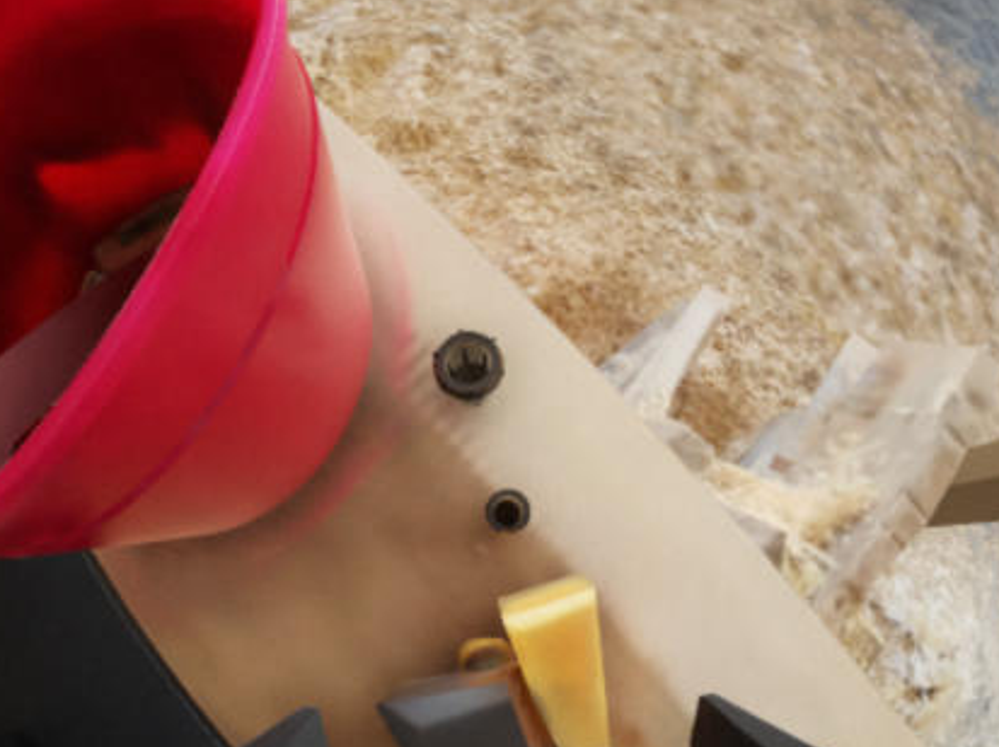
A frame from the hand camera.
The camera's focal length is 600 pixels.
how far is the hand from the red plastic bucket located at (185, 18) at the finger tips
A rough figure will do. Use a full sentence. Distance from the claw tips to the red plastic bucket located at (185, 18) is estimated at 16 centimeters.
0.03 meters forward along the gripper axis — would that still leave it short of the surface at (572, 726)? nope
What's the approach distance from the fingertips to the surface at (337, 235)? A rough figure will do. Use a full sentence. The gripper's remaining advance to be level with the surface at (337, 235) is 2 centimeters.
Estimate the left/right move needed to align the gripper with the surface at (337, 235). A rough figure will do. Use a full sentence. In the left-right direction, the surface at (337, 235) is displaced from the claw by 3 centimeters left.
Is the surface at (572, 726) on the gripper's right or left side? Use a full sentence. To line up with the surface at (572, 726), the gripper must shift right.
